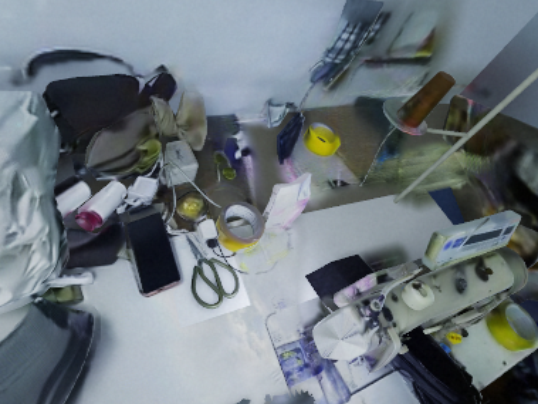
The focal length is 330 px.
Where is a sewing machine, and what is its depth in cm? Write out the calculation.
Location: (473, 255)
Edge pixels: (281, 370), (514, 251)
Size in pixels = √((514 - 281)² + (370 - 251)²) = 262 px
Physical size ≈ 56.3 cm
Depth = focal length · physical size / size in pixels = 330 · 56.3 / 262 = 70.9 cm
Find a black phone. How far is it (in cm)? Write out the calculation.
Location: (152, 253)
Edge pixels: (142, 217), (163, 288)
Size in pixels = √((163 - 142)² + (288 - 217)²) = 74 px
Physical size ≈ 15.4 cm
Depth = focal length · physical size / size in pixels = 330 · 15.4 / 74 = 68.7 cm
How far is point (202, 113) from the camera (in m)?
0.891
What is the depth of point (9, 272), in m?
0.513
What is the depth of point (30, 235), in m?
0.536
